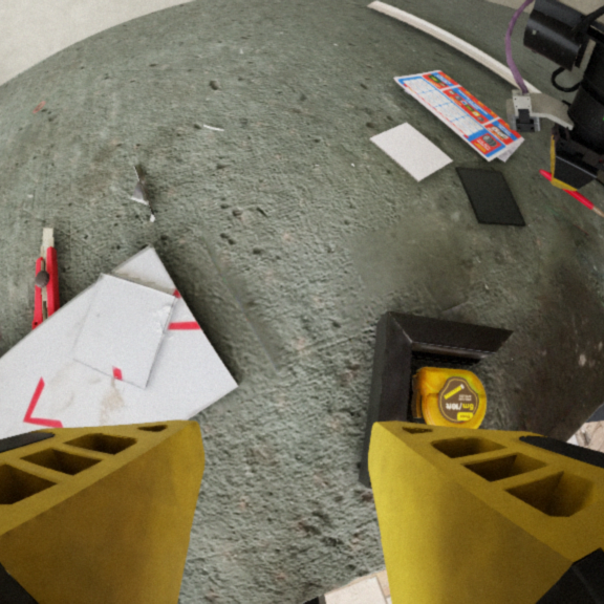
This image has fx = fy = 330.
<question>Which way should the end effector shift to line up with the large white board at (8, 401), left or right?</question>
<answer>Left</answer>
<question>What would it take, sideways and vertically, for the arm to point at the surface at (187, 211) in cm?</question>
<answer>12.1 centimeters to the left; 6.8 centimeters up</answer>
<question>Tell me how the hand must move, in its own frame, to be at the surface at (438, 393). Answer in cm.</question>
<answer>12.4 centimeters to the right; 8.4 centimeters down; 16.2 centimeters forward</answer>
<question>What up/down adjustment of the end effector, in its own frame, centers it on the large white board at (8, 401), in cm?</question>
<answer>11.4 centimeters down</answer>
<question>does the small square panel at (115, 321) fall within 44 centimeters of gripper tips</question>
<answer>Yep</answer>
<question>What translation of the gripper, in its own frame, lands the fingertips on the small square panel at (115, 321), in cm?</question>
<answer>17.1 centimeters to the left; 3.5 centimeters down; 20.8 centimeters forward</answer>
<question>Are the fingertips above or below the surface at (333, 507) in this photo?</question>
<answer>Above</answer>
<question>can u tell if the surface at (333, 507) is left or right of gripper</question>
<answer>Right</answer>
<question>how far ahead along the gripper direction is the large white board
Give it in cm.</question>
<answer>Roughly 15.4 centimeters</answer>
